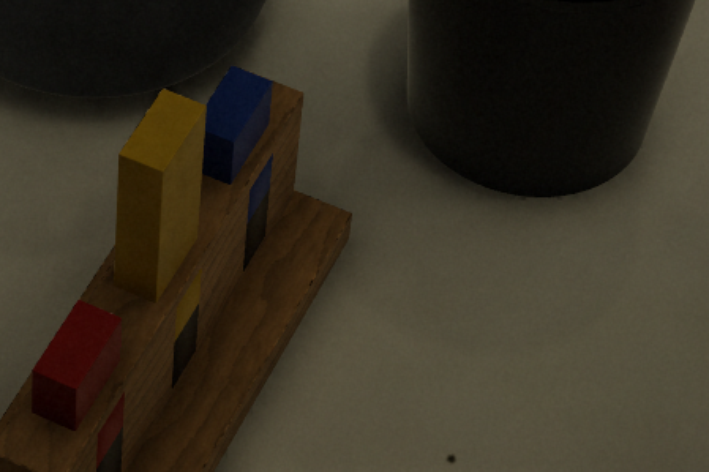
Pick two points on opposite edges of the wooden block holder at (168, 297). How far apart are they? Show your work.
Actual span ≈ 4.5 cm
Opposite edges: (101, 265), (282, 352)
Span in pixels = √((282 - 101)² + (352 - 265)²) = 201 px
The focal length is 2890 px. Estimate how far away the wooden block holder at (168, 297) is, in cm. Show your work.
Depth = focal length · actual span / span in pixels = 2890 · 4.5 / 201 = 64.7 cm
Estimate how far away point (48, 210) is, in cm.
67.3
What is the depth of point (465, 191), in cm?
68.0
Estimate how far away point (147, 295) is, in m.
0.596
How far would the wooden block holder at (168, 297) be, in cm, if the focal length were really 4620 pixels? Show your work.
Depth = focal length · actual span / span in pixels = 4620 · 4.5 / 201 = 103.4 cm
